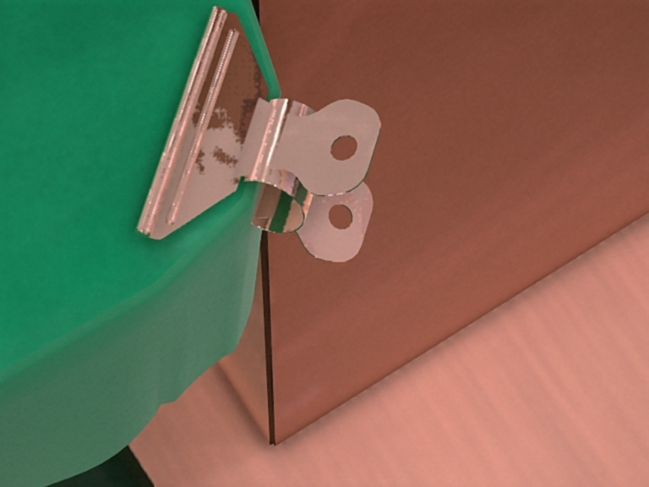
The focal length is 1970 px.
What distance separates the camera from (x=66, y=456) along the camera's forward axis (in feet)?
2.155

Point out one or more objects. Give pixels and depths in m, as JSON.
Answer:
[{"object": "bulldog clip", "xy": [261, 144], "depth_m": 0.555}]

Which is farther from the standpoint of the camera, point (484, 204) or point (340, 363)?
point (340, 363)

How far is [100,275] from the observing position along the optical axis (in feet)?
1.792

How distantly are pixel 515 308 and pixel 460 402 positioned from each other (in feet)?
0.209

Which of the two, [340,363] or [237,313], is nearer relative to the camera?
[237,313]

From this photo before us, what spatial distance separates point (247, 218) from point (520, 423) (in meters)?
0.552

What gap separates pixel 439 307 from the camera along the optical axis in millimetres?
1034

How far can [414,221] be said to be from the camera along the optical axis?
2.871ft

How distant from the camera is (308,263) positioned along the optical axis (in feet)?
2.739

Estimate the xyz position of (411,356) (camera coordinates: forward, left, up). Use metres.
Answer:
(1.092, -0.048, -0.063)

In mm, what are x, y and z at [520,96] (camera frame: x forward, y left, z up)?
(812, -81, 60)

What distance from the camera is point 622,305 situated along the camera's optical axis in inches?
43.93

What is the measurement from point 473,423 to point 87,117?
1.855 ft

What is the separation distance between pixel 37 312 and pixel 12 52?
0.080m

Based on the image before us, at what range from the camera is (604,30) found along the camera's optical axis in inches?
31.59

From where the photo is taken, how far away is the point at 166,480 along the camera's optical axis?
1.077m

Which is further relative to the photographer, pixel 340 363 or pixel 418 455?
pixel 418 455
